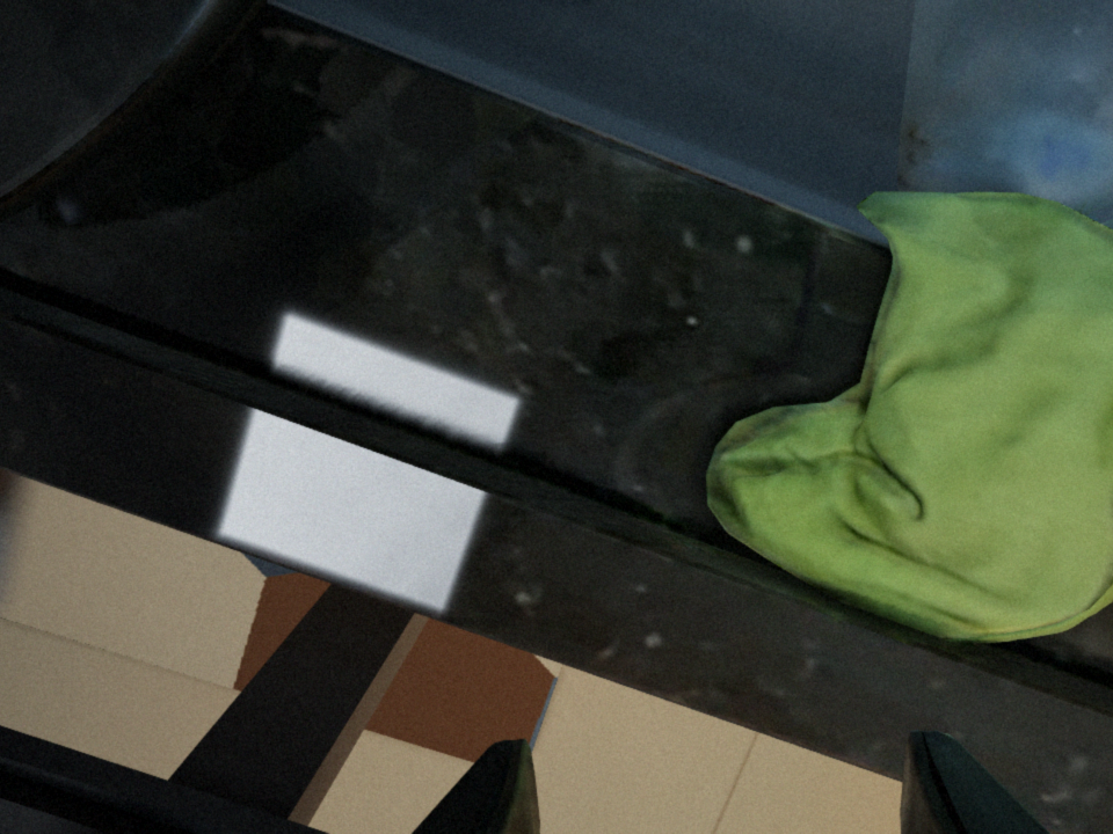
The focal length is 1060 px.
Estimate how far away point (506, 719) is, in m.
1.371
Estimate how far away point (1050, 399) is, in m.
0.308
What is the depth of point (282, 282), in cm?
30.7
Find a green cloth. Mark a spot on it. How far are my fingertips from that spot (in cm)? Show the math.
Where the fingertips would meet: pixel (712, 798), depth ≈ 9.7 cm
Green cloth: pixel (1038, 337), depth ≈ 30.4 cm
Forward = object depth − fingertip depth = 30.4 − 9.7 = 20.7 cm
Right of the fingertips ≈ 9.4 cm
Down from the fingertips ≈ -5.8 cm
Straight-line distance = √(forward² + right² + down²) = √(20.7² + 9.4² + (-5.8)²) = 23.5 cm
